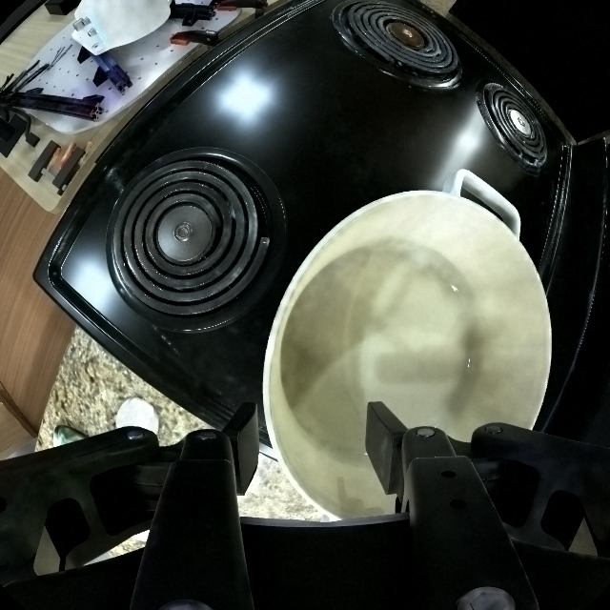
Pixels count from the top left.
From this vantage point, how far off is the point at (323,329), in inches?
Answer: 10.0
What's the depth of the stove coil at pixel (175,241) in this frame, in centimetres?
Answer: 23.7
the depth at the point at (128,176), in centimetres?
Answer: 24.0
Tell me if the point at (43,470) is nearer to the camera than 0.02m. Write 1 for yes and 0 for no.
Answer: 0
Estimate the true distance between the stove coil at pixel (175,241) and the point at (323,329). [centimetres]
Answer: 15.7
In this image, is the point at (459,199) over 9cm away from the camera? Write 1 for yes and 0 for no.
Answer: 1
